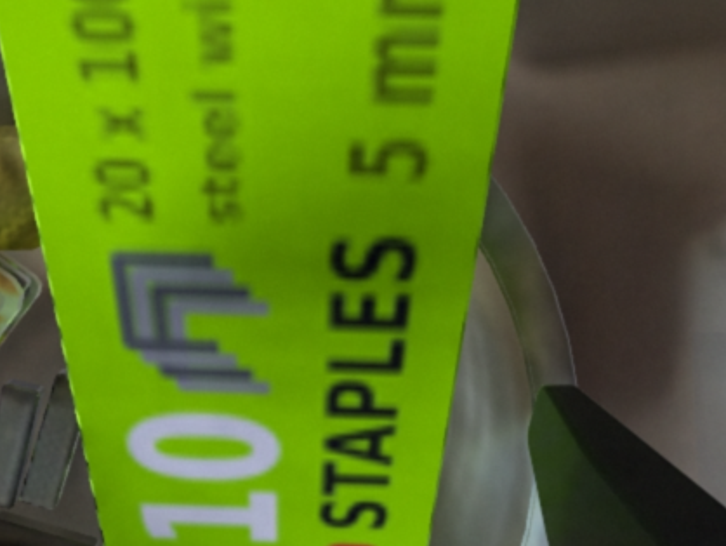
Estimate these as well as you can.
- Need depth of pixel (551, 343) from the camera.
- The scene depth at pixel (551, 343) is 144 mm.
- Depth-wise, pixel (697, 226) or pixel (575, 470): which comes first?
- Pixel (697, 226) and pixel (575, 470) differ in depth, and the closer of them is pixel (575, 470).
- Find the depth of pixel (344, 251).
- In camera coordinates, pixel (344, 251) has a depth of 104 mm.
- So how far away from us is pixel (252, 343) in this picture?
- Relative to the camera, pixel (252, 343) sits at a depth of 112 mm.
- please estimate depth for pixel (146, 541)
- In camera coordinates, pixel (146, 541) has a depth of 135 mm.
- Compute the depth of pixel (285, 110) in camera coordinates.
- The photo places pixel (285, 110) at a depth of 93 mm.
